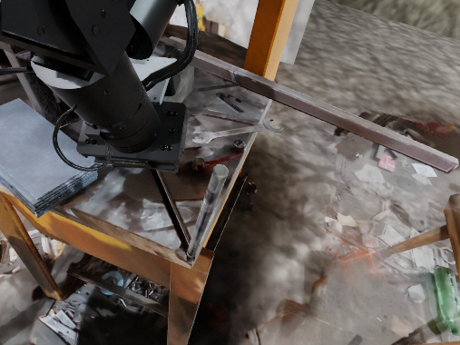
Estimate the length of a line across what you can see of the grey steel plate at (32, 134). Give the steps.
Actual span ≈ 10.3 cm
Edges: (1, 167), (46, 119)
Apparent span = √((46 - 1)² + (167 - 119)²) = 66 px
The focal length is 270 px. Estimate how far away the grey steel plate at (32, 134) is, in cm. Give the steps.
Depth = focal length × actual span / apparent span = 270 × 10.3 / 66 = 42.1 cm
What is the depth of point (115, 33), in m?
0.146
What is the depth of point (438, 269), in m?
1.280
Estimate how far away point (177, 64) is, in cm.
23.3
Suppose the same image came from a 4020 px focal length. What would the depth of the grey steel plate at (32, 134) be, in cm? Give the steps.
Depth = focal length × actual span / apparent span = 4020 × 10.3 / 66 = 627.4 cm
